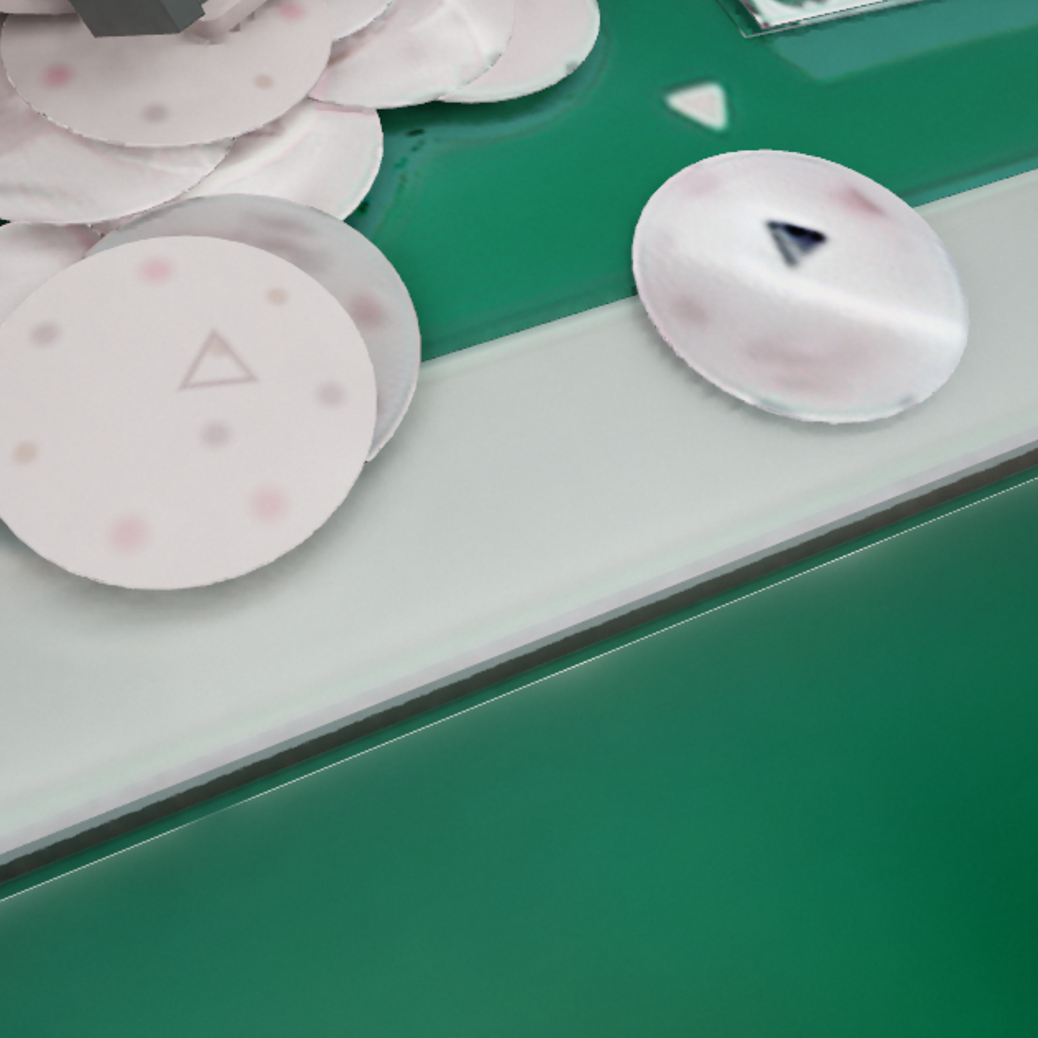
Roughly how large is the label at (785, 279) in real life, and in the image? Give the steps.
Physical size ≈ 5.0 cm
Edges: (643, 208), (957, 365)
Apparent size = √((957 − 643)² + (365 − 208)²) = 351 px
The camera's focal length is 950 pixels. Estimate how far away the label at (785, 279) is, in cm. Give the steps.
Distance = focal length × physical size ÷ apparent size = 950 × 5.0 ÷ 351 = 13.5 cm
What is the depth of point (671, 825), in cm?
11.1
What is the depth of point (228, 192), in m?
0.140
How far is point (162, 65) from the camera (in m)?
0.141
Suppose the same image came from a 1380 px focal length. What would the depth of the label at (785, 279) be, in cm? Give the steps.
Distance = focal length × physical size ÷ apparent size = 1380 × 5.0 ÷ 351 = 19.7 cm
